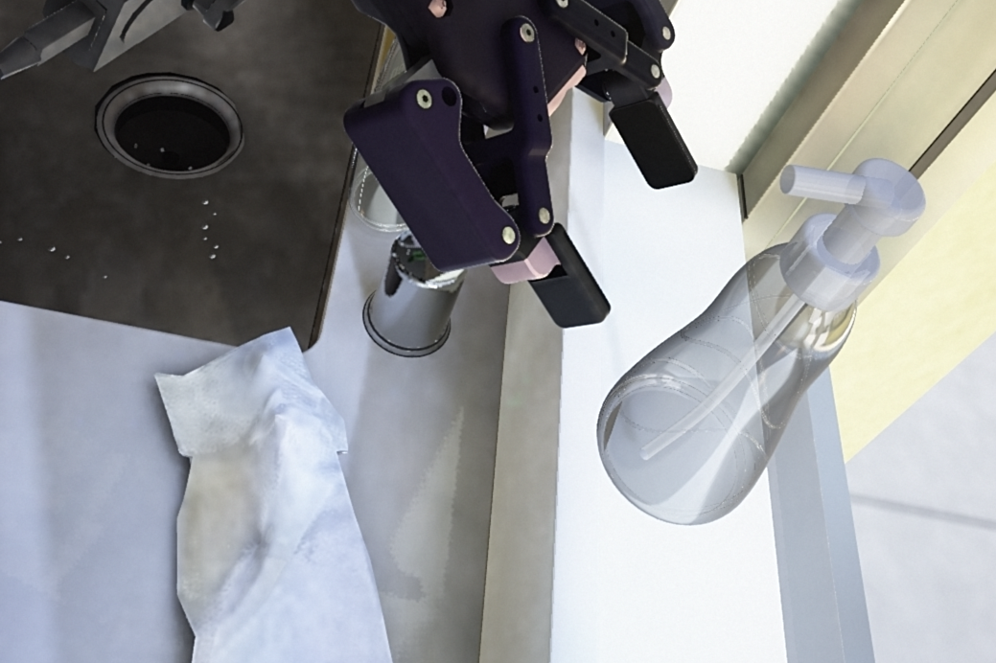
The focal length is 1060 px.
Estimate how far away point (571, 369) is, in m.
0.485
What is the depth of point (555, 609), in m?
0.411
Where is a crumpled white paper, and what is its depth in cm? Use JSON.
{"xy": [295, 543], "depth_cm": 45.8}
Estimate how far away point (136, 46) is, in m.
0.860
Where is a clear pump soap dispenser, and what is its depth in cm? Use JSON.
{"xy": [753, 344], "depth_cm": 38.1}
